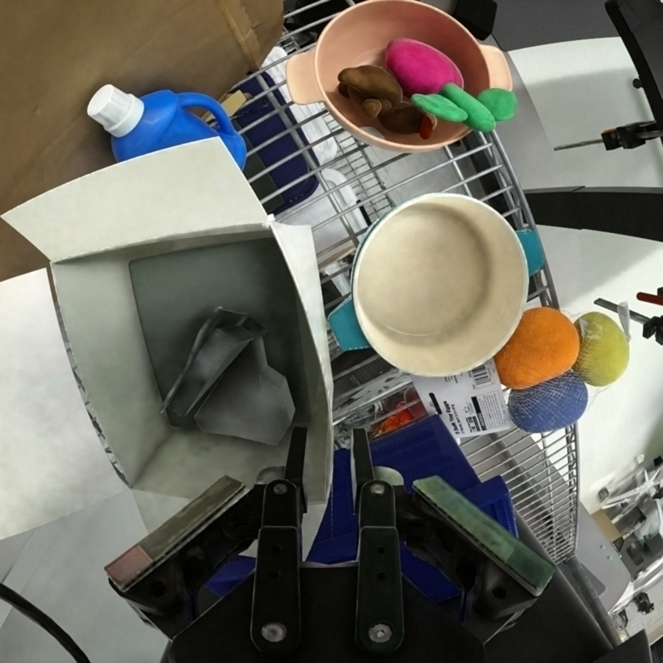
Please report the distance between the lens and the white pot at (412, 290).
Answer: Approximately 265 millimetres.
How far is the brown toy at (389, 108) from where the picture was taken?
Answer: Approximately 180 millimetres.
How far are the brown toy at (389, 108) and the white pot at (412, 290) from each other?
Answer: Approximately 141 millimetres.
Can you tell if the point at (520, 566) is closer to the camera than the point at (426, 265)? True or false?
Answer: True.
